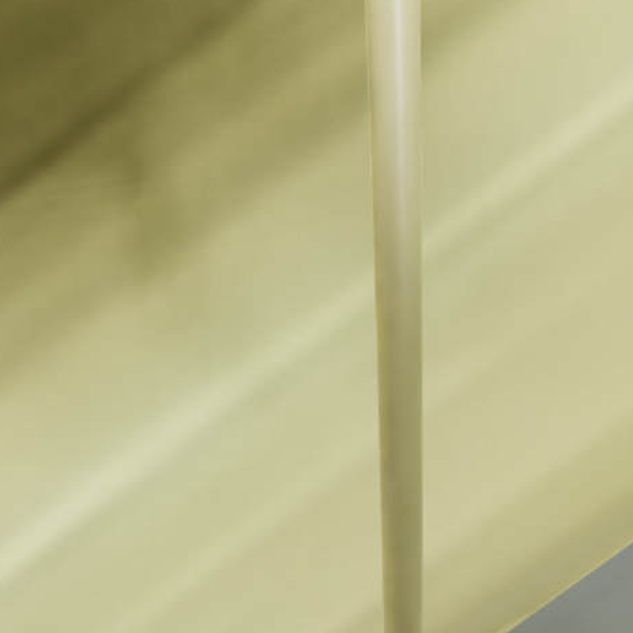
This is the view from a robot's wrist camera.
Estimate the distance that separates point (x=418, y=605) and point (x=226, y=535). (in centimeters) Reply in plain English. Point (x=418, y=605) and point (x=226, y=535) sit about 12.7 centimeters from each other.
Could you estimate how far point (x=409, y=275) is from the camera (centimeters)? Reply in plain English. Point (x=409, y=275) lies at roughly 8.5 centimeters from the camera.
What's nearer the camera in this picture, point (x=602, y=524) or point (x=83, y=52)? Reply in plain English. In the comparison between point (x=602, y=524) and point (x=83, y=52), the closer to the camera is point (x=83, y=52).
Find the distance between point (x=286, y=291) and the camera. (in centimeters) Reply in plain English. From where the picture was taken, point (x=286, y=291) is about 19.9 centimeters away.
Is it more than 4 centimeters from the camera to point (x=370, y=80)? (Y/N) Y
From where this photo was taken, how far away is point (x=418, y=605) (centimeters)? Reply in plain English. Seen from the camera, point (x=418, y=605) lies at a depth of 10.1 centimeters.
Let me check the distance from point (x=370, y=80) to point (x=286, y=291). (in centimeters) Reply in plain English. The segment joining point (x=370, y=80) and point (x=286, y=291) has a length of 12.2 centimeters.
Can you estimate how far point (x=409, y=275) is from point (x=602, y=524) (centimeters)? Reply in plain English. A string stretched from point (x=602, y=524) to point (x=409, y=275) would measure 18.4 centimeters.
